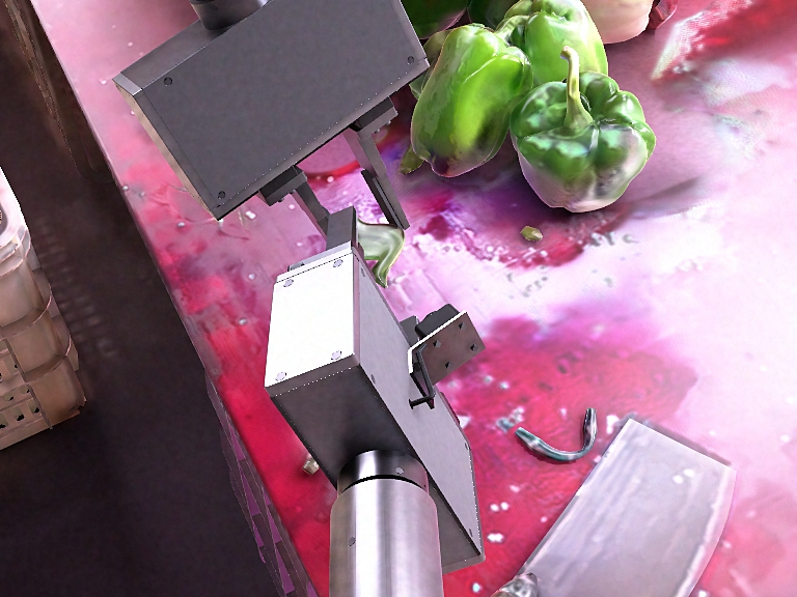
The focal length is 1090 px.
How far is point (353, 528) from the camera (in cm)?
45.8
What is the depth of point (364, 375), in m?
0.47
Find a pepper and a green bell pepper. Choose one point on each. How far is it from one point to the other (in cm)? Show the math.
Pepper: pixel (482, 110), depth ≈ 78.9 cm
Green bell pepper: pixel (587, 131), depth ≈ 77.0 cm
Difference across the image ≈ 7.6 cm
Depth difference = 78.9 - 77.0 = 1.9 cm
Distance = sqrt(difference across the image^2 + depth difference^2) = sqrt(7.6^2 + 1.9^2) = 7.8 cm
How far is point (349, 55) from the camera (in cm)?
59.1
